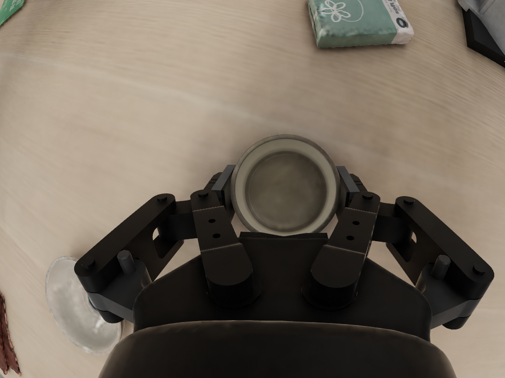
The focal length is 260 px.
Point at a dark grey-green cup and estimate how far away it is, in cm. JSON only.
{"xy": [263, 181], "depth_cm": 16.2}
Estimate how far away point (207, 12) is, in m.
0.19
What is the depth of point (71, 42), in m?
0.19
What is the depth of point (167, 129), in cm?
17.5
